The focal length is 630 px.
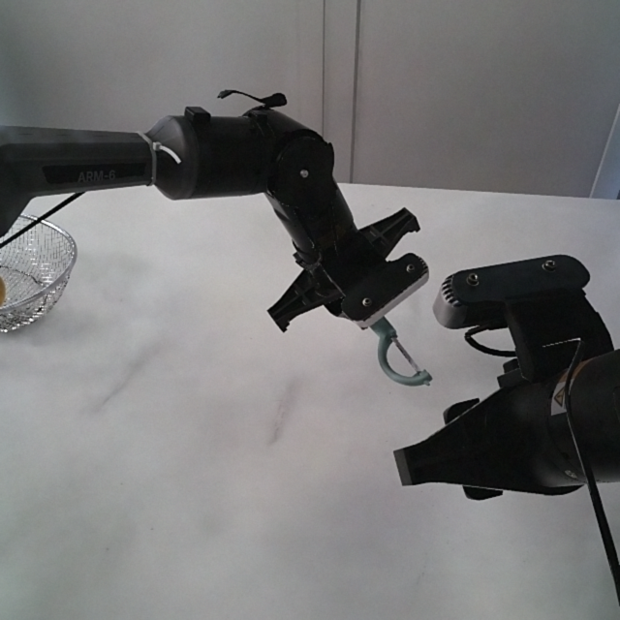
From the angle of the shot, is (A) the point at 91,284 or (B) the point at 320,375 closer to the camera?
(B) the point at 320,375

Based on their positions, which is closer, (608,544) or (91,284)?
(608,544)

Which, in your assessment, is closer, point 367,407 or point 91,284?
point 367,407

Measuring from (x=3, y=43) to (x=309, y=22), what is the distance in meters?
0.68

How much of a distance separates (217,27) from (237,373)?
2.995 ft

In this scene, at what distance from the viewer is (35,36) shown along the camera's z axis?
4.502ft

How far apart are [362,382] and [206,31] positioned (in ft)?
3.15

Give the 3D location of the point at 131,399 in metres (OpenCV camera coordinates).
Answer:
(-0.185, 0.093, 0.654)

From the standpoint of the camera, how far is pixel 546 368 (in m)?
0.31

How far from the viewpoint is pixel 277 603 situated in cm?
48.9

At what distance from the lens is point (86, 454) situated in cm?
60.0

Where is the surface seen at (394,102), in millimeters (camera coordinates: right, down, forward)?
(183, -447, 1359)

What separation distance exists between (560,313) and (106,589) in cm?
40.3

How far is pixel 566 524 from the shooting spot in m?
0.54

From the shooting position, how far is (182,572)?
509 millimetres

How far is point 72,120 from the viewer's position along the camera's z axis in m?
1.49

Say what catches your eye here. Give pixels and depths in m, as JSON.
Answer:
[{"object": "green peeler", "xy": [387, 333], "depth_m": 0.625}, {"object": "silver wire mesh basket", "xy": [66, 234], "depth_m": 0.772}]

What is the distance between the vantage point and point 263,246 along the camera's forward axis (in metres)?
0.88
